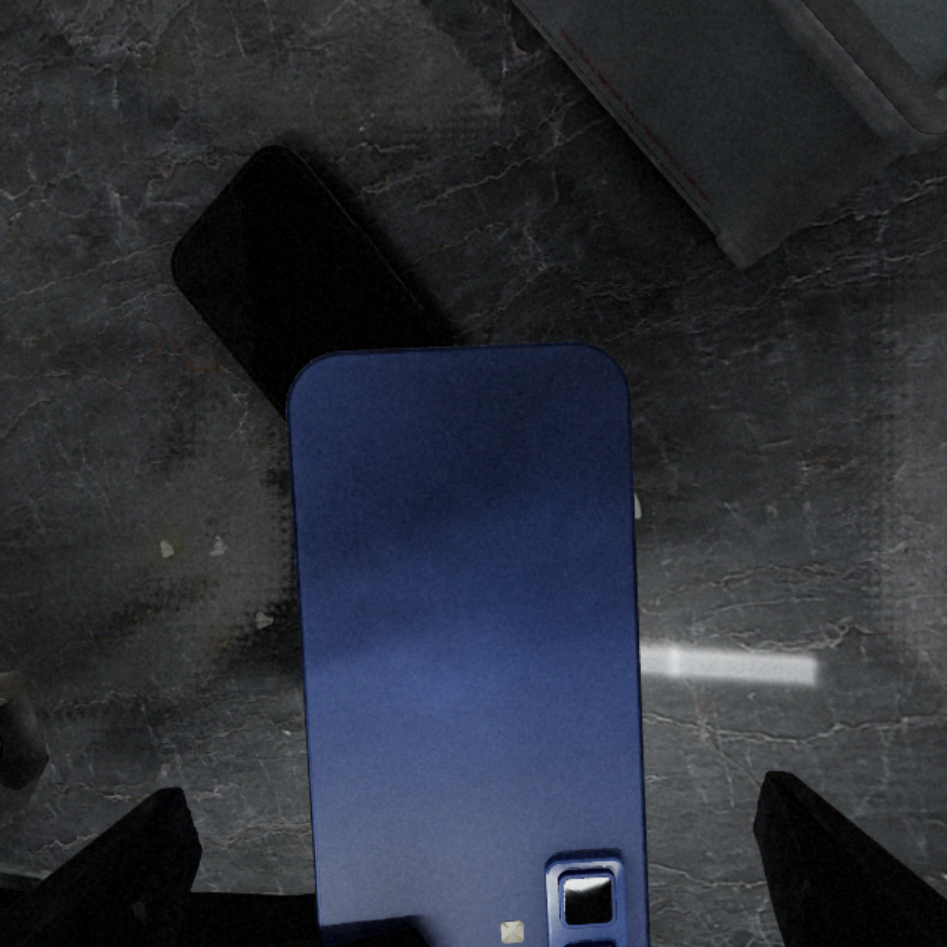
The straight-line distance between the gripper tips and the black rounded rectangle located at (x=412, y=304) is 6.9 inches.
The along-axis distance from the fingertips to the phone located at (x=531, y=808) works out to 0.8 inches.
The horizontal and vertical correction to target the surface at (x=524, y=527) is 0.5 inches right and 1.4 inches up.
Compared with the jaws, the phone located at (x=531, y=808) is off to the right.
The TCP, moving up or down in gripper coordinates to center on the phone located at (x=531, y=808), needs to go 0.9 inches down.
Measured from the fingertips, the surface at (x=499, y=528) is 2.1 inches away.
